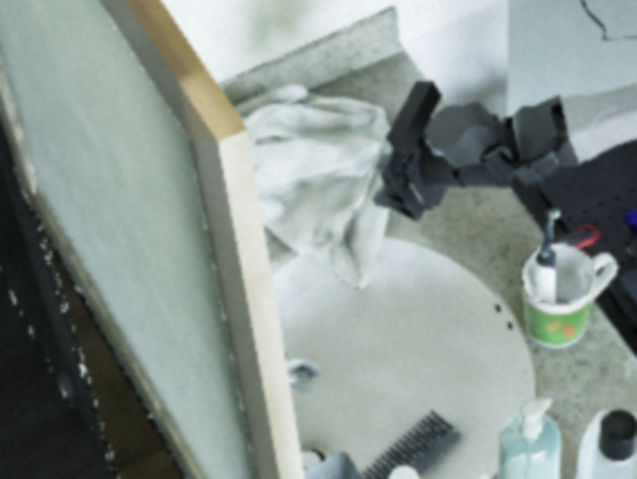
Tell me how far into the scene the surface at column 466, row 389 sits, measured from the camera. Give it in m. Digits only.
2.64

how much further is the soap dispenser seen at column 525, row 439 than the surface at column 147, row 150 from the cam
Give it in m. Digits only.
0.60

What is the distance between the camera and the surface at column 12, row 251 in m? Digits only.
3.65

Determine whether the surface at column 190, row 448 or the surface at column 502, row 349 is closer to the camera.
surface at column 190, row 448

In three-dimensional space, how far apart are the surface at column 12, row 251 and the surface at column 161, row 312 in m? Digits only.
1.67

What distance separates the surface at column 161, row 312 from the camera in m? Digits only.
2.03

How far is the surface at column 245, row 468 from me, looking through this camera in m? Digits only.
1.97

